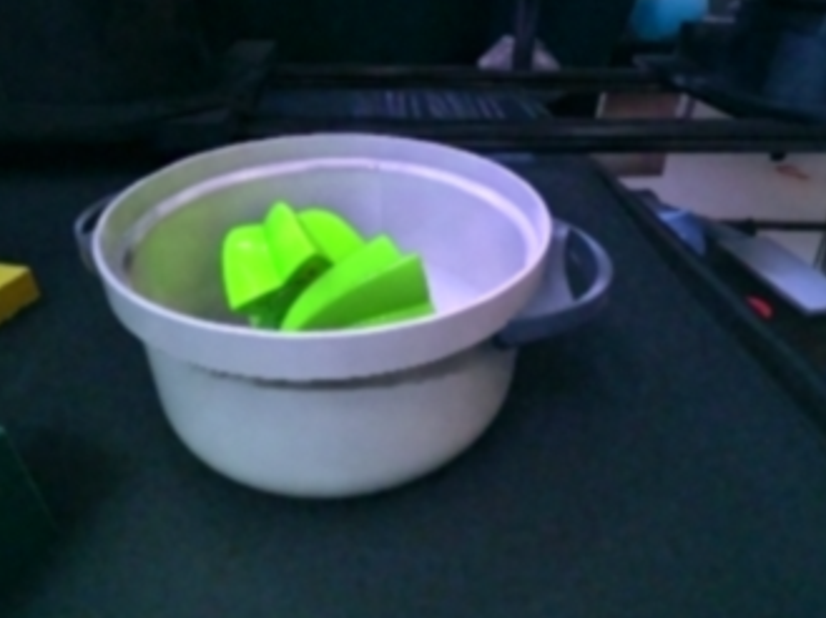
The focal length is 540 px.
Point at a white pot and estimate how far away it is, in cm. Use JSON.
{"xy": [287, 423], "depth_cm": 11.6}
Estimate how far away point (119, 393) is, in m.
0.167
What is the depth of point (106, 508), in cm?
13.4
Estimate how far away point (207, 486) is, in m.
0.140
